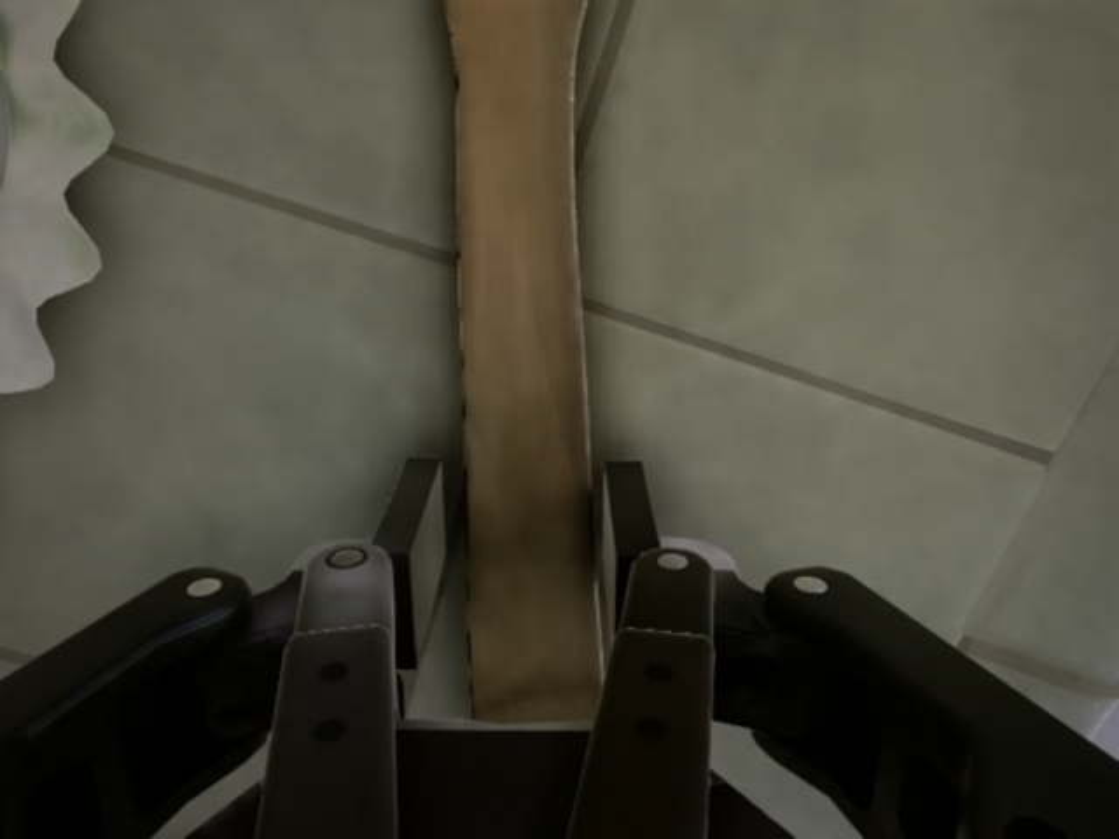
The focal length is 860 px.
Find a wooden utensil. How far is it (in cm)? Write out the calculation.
Location: (541, 464)
Edge pixels: (461, 362), (585, 359)
Size in the image = √((585 − 461)² + (362 − 359)²) = 124 px
Physical size ≈ 2.2 cm
Distance = focal length × physical size ÷ size in the image = 860 × 2.2 ÷ 124 = 15.3 cm
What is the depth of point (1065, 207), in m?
0.152
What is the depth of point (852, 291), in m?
0.157
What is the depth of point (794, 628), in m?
0.112
